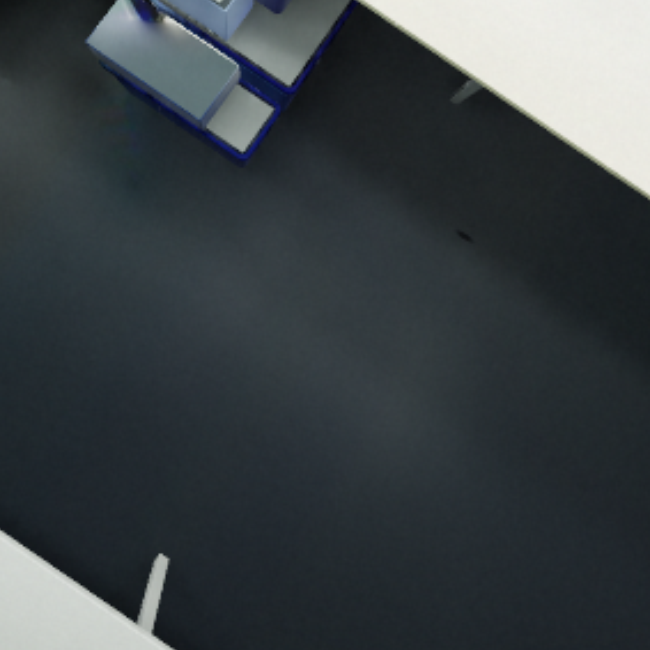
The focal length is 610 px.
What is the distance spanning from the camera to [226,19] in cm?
164.9

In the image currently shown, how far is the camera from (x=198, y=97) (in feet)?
5.614

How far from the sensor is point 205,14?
1.708m

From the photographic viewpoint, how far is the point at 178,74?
1.693 m

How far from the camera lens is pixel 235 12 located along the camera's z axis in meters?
1.687

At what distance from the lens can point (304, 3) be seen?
1855 mm
